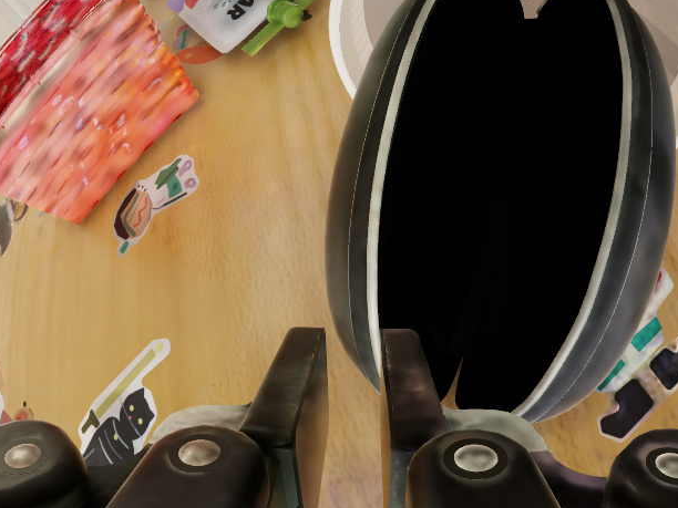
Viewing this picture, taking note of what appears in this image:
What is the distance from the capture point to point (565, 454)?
0.120 meters

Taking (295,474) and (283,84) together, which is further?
(283,84)

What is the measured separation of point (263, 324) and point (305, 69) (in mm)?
136

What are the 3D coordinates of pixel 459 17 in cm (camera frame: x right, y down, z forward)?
(4.8, -9.7, 15.6)

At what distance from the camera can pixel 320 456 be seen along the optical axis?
0.067m

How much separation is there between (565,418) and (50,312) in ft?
0.867

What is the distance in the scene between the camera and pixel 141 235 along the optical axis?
0.703 ft

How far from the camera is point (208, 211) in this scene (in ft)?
0.668

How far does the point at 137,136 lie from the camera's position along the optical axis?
9.01 inches

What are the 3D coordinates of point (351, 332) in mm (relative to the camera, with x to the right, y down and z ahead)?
(3, 20, 110)

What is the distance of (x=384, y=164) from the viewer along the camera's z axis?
96mm

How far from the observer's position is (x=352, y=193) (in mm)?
103

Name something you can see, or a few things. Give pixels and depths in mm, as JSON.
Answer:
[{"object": "package", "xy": [218, 3], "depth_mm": 246}, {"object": "red basket", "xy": [67, 113], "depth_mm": 184}, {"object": "black case", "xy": [555, 113], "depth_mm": 124}]

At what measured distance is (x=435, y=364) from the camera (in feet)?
0.463

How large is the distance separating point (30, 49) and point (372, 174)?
0.962ft

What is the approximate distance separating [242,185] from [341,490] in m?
0.140

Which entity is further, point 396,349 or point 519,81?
point 519,81
